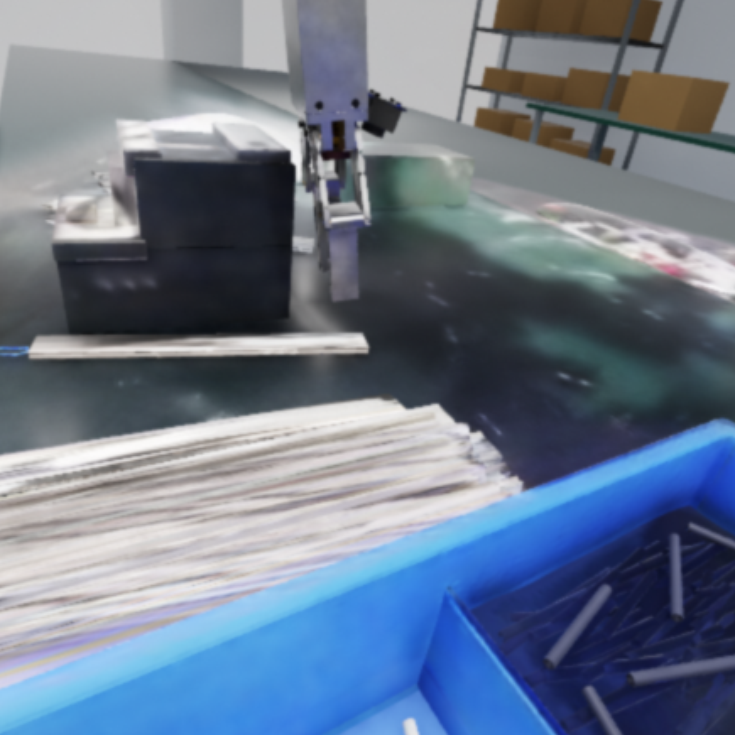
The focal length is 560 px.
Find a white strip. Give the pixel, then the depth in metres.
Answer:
(321, 343), 0.485 metres

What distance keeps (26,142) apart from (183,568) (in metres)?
1.13

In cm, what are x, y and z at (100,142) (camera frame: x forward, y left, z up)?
(112.8, 53.9, 46.0)

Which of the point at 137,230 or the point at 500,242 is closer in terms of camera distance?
the point at 137,230

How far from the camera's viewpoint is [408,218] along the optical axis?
0.90 metres

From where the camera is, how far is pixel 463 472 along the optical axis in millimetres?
287

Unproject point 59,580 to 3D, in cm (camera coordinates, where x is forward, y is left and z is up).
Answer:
(20.7, 11.3, -7.7)

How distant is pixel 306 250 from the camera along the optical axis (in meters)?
0.69

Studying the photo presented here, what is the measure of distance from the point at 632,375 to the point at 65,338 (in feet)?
1.61

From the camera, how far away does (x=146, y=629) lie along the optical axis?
0.660ft

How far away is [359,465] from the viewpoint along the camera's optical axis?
0.28 m

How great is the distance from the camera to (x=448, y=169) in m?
0.96

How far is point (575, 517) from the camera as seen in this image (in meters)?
0.23

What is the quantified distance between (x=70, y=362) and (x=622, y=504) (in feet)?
1.28

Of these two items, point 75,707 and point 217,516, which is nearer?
point 75,707

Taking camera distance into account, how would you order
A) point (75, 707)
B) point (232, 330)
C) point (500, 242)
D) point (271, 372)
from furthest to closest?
point (500, 242) > point (232, 330) > point (271, 372) > point (75, 707)

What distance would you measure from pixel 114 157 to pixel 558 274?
543 mm

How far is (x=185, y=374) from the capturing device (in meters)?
0.43

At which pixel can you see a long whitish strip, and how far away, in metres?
(49,568), 0.212 metres
